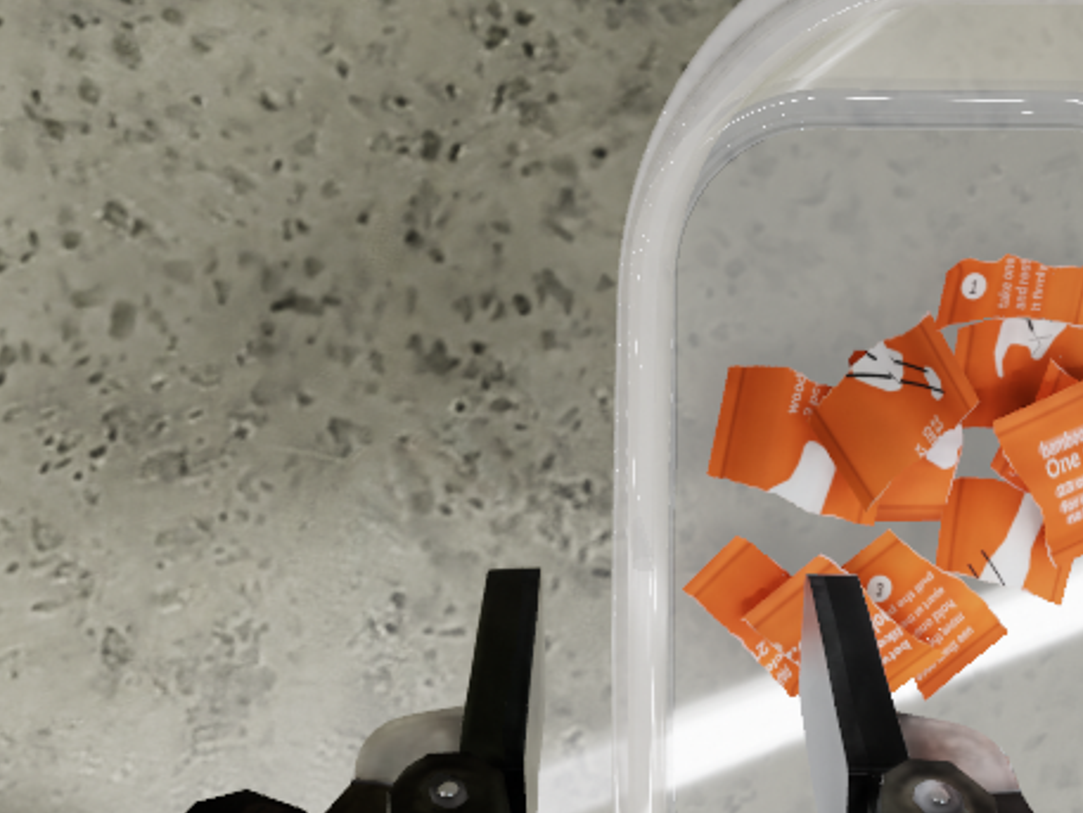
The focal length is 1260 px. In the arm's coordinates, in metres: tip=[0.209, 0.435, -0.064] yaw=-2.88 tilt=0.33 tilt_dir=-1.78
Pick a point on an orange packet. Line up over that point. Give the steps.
Orange packet: pixel (1069, 430)
Going straight down, the gripper lands at: (643, 579)
Error right in the picture ≈ 0.071 m
Error up in the picture ≈ 0.020 m
Picture right, in the arm's axes = (cos(yaw), sin(yaw)) = (cos(-2.88), sin(-2.88)) = (-0.966, -0.259)
Picture up, in the arm's axes = (-sin(yaw), cos(yaw)) = (0.259, -0.966)
Move = error right × picture right + error up × picture up = 0.071 × (-0.966, -0.259) + 0.020 × (0.259, -0.966) = (-0.063, -0.038) m
New position = tip + move = (0.209, 0.435) + (-0.063, -0.038) = (0.146, 0.397) m
Length of the move = √((-0.063)² + (-0.038)²) = 0.074 m
Already lined up (within 0.02 m)? 0.074 ≥ 0.02, so no
